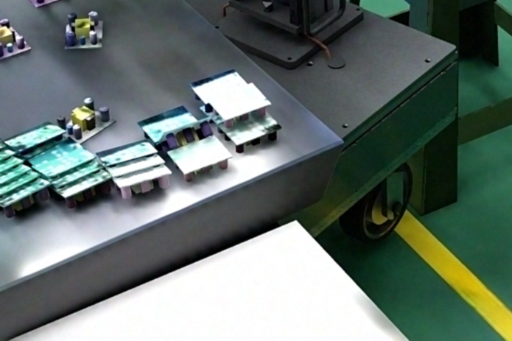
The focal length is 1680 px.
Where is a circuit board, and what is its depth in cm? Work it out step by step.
Pixel: (186, 137)
Opposite edges: (161, 146), (209, 123)
Span in pixels = √((209 - 161)² + (146 - 123)²) = 53 px
Real span ≈ 5.4 cm
Depth = focal length × real span / span in pixels = 1680 × 5.4 / 53 = 171.2 cm
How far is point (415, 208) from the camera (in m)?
2.88
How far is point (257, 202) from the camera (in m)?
1.66
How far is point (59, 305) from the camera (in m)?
1.57
